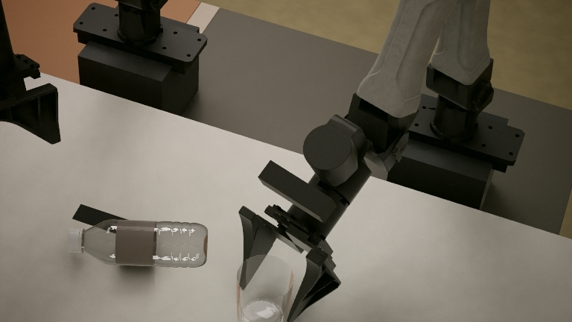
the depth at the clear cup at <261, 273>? 4.7 ft
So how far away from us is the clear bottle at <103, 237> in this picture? 4.7 ft
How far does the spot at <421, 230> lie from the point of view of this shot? 5.1 ft
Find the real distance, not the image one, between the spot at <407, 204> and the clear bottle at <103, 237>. 1.4 ft
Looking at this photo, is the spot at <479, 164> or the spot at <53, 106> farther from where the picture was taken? the spot at <479, 164>
